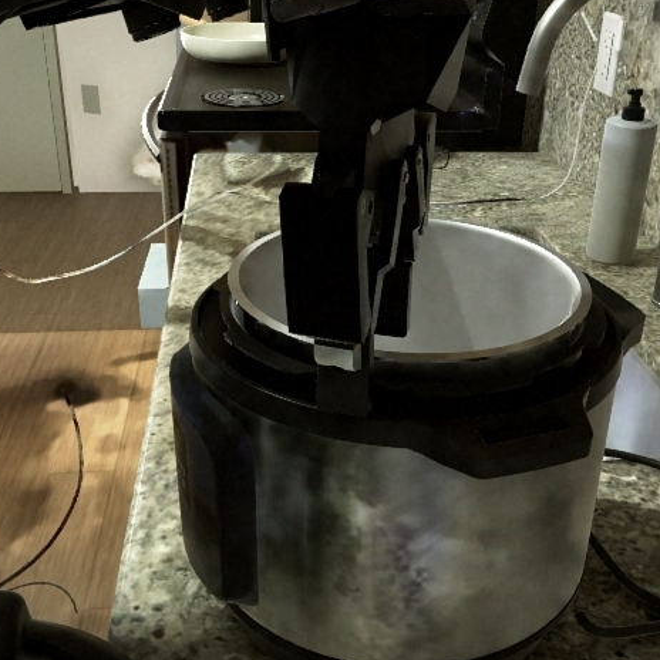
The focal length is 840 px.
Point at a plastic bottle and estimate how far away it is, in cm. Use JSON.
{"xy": [626, 164], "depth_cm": 99.1}
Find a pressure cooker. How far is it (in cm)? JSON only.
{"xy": [315, 532], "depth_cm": 39.9}
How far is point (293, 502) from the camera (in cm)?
39.7
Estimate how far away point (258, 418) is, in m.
0.390
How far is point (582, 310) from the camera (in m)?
0.424
